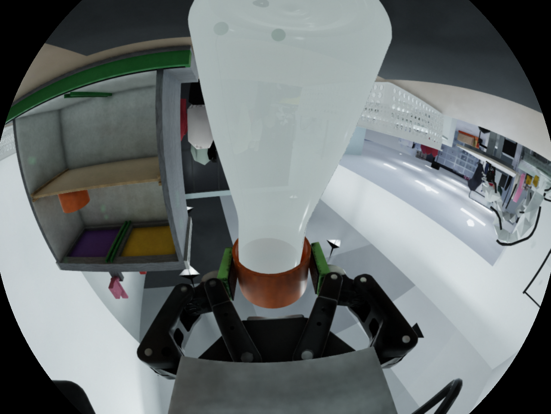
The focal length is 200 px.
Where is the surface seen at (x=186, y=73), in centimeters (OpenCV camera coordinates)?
(-11.2, -16.7, 18.8)

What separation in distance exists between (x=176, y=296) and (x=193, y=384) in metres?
0.08

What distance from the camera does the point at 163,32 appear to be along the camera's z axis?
0.09 m

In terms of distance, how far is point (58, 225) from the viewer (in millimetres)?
199

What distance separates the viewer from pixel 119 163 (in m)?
0.26

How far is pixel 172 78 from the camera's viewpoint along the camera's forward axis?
0.19m

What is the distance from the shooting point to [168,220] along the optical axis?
23.2 centimetres

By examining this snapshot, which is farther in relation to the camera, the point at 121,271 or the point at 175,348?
the point at 121,271

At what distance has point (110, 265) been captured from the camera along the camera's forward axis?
22.9cm

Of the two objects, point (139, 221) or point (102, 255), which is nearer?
point (102, 255)

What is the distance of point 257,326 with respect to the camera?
87 millimetres

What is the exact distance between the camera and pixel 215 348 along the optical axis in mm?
72

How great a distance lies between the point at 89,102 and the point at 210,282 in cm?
38.3

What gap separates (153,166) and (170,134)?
60 millimetres

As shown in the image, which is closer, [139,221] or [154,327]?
[154,327]

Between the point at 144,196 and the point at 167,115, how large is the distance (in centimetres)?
19.8

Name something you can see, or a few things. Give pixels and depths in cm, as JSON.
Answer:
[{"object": "grey box", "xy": [123, 86], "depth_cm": 18.6}, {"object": "orange cylindrical container", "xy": [283, 291], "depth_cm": 12.3}, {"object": "shelf", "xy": [63, 183], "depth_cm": 17.4}]

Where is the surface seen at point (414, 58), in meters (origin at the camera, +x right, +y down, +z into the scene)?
(0.106, -0.114, 0.091)
